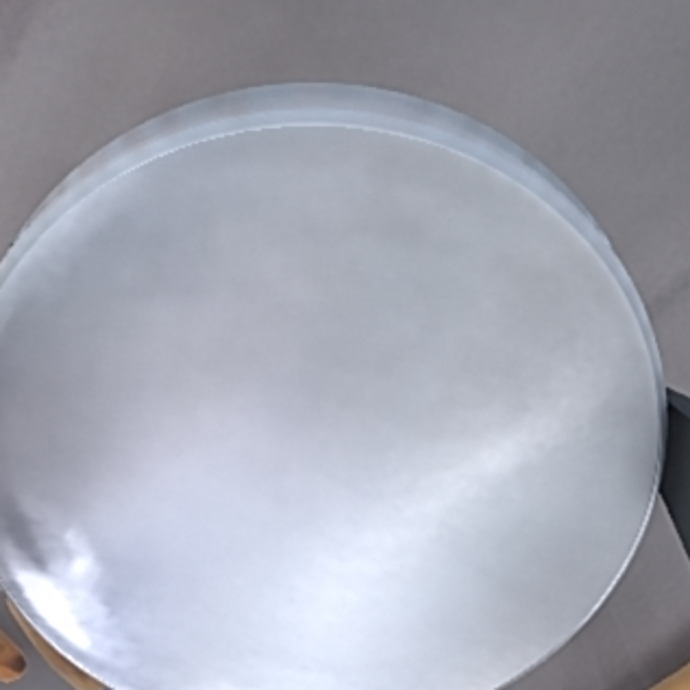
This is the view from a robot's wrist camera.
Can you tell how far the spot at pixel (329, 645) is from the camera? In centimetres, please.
Around 13.2 centimetres
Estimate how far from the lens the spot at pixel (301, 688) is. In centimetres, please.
Around 13.5 centimetres
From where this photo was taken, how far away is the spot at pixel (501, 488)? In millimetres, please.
Around 122 millimetres
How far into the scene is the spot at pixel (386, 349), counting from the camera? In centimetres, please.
Around 11.2 centimetres
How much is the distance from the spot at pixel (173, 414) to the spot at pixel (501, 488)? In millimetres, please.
Around 43 millimetres
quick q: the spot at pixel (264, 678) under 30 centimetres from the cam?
Yes
